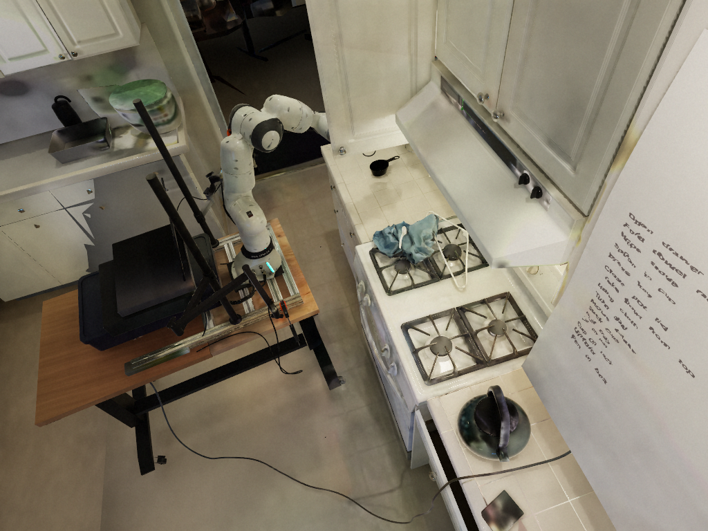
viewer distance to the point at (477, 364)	1.51 m
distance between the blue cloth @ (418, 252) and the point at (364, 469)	1.20 m
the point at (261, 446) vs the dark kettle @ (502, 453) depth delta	1.10 m
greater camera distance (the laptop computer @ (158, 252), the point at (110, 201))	the point at (110, 201)
